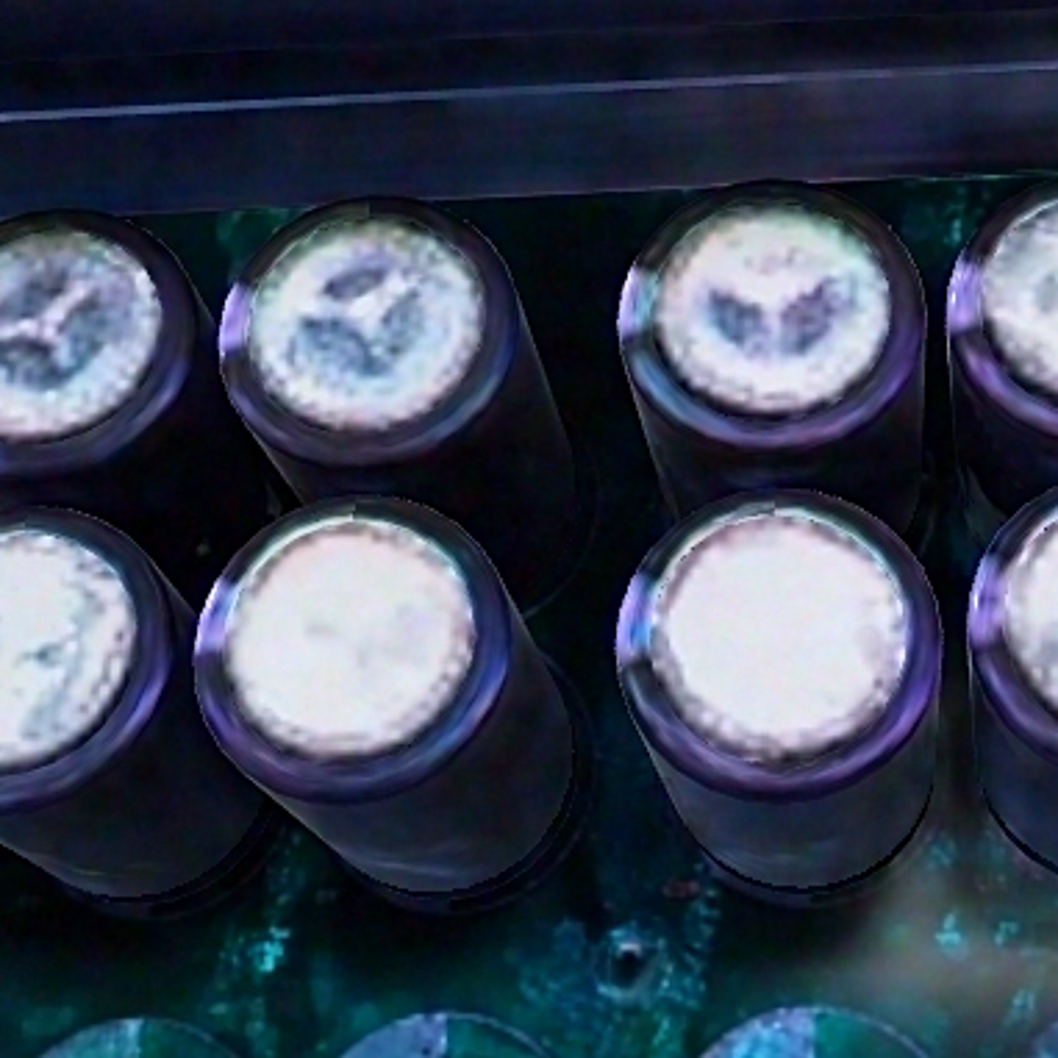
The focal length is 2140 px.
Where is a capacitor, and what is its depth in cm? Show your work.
Location: (431, 676)
Endpoints: (286, 807), (505, 588)
Size in pixels = √((505 − 286)² + (807 − 588)²) = 310 px
Real size ≈ 3.3 cm
Distance = focal length × real size ÷ size in pixels = 2140 × 3.3 ÷ 310 = 22.8 cm
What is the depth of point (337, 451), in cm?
24.0
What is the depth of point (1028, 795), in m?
0.244
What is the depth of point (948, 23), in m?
0.326
